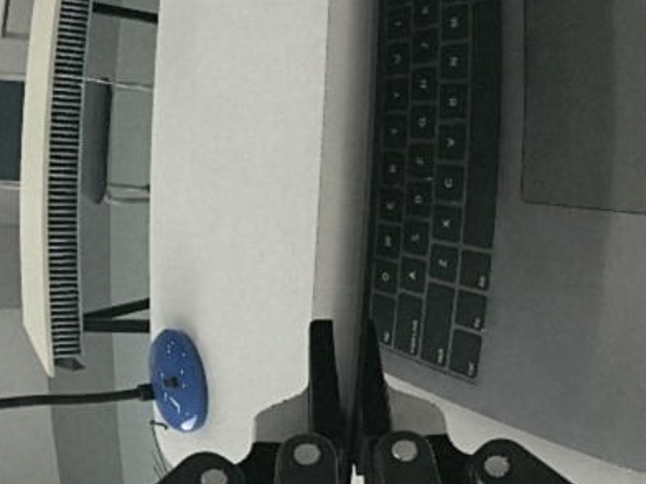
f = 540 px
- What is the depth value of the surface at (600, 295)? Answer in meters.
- Roughly 0.188 meters from the viewpoint.
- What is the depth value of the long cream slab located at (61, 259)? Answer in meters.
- Roughly 1.275 meters from the viewpoint.
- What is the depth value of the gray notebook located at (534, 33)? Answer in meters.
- Roughly 0.199 meters from the viewpoint.
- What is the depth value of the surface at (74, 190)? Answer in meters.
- Roughly 1.261 meters from the viewpoint.
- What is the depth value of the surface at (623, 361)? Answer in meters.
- Roughly 0.181 meters from the viewpoint.
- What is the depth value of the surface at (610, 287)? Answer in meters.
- Roughly 0.184 meters from the viewpoint.
